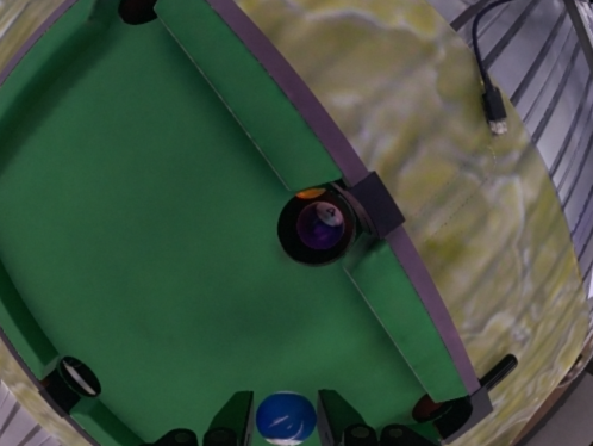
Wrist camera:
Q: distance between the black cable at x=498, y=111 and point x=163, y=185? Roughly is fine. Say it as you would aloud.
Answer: twenty-three centimetres
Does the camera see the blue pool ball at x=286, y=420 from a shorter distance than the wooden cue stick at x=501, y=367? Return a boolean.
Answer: true
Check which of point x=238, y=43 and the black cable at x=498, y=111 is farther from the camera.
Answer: the black cable at x=498, y=111
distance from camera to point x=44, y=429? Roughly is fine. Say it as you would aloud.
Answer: nineteen centimetres
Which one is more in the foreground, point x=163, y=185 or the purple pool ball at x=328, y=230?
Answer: point x=163, y=185
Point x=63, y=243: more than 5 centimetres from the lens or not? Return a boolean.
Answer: true
